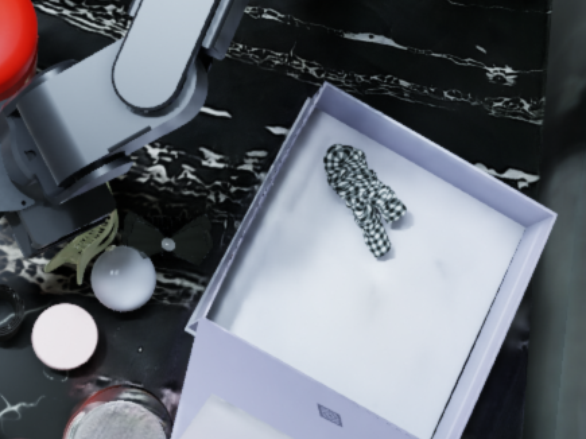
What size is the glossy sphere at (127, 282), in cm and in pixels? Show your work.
Real size ≈ 5.2 cm
Edges: (95, 261), (150, 297)
Apparent size = √((150 − 95)² + (297 − 261)²) = 66 px
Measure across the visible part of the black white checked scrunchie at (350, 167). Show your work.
Real size ≈ 3.6 cm
Edges: (347, 207), (383, 184)
Apparent size = √((383 − 347)² + (207 − 184)²) = 43 px
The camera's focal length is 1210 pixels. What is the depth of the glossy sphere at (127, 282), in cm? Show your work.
Depth = focal length × real size / apparent size = 1210 × 5.2 / 66 = 95.3 cm
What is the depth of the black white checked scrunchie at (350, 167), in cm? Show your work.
Depth = focal length × real size / apparent size = 1210 × 3.6 / 43 = 101.3 cm
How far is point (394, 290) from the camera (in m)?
1.02
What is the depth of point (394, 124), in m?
1.00
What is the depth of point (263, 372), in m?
0.90
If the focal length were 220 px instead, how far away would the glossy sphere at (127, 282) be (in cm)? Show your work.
Depth = focal length × real size / apparent size = 220 × 5.2 / 66 = 17.3 cm
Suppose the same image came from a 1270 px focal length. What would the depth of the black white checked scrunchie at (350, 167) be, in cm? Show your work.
Depth = focal length × real size / apparent size = 1270 × 3.6 / 43 = 106.3 cm
